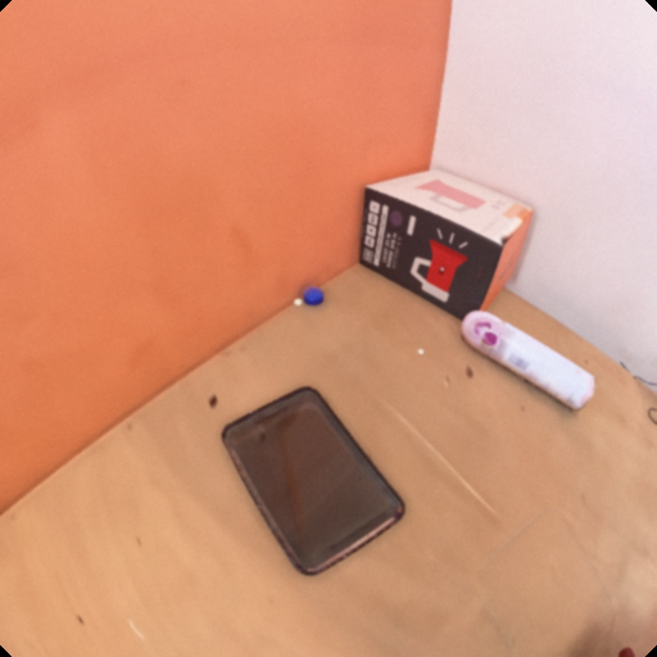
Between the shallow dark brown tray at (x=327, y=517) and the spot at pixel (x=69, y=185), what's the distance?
about 35.5 cm
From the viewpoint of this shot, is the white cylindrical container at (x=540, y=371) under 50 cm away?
yes
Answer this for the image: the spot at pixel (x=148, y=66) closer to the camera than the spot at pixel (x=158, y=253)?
yes
